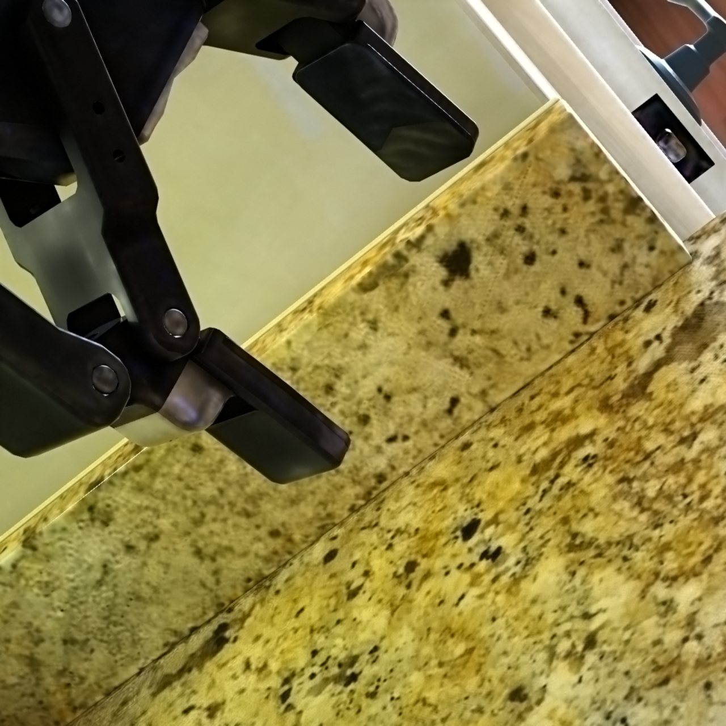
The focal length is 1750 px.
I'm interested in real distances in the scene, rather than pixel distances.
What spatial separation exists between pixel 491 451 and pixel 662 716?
0.23 m

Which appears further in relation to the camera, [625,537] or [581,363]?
[581,363]

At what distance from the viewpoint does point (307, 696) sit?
80.6 centimetres

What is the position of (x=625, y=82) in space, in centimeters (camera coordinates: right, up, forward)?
(14.2, 15.2, 94.7)

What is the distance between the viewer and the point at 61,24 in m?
0.30

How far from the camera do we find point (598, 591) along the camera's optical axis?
71.4cm

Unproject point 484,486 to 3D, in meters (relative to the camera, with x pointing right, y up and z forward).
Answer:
(0.057, -0.058, 0.827)

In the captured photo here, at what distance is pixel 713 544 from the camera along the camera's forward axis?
685mm

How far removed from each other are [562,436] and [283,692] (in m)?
0.18

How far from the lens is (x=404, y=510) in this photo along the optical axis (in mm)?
862

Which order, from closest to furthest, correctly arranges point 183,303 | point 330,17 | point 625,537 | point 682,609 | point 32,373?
point 32,373 < point 183,303 < point 330,17 < point 682,609 < point 625,537

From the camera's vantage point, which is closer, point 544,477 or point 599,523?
point 599,523

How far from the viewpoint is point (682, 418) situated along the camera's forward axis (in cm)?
75.7

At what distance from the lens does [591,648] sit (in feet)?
2.27

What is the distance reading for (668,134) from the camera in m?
0.95

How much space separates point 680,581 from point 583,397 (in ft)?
0.51

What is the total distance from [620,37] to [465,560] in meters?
0.31

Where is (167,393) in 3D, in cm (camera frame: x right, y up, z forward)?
(-3.4, -0.5, 30.8)

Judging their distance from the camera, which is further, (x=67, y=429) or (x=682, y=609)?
(x=682, y=609)

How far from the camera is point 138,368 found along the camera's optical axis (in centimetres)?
30.6

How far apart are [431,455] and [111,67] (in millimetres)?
581

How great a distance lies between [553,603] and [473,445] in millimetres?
146

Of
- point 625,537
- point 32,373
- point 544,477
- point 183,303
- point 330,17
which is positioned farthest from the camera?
point 544,477
